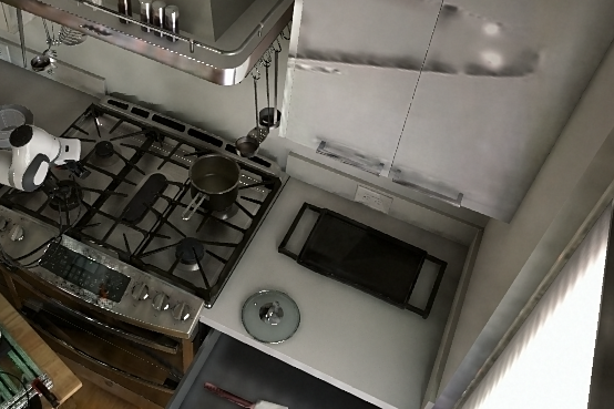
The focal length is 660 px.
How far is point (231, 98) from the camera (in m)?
2.256
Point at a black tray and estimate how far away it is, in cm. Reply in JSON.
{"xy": [338, 252], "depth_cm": 213.3}
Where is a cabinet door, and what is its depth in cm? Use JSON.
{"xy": [462, 134], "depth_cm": 151.6}
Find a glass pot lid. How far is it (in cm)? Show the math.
Pixel: (279, 313)
Edge pixels: (241, 316), (300, 316)
Span in the image = 300 - 241 = 59 px
Real span ≈ 17.3 cm
Depth = focal length · real span / span in the image = 660 · 17.3 / 59 = 193.5 cm
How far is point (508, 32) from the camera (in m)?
1.304
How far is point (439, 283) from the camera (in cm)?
206.0
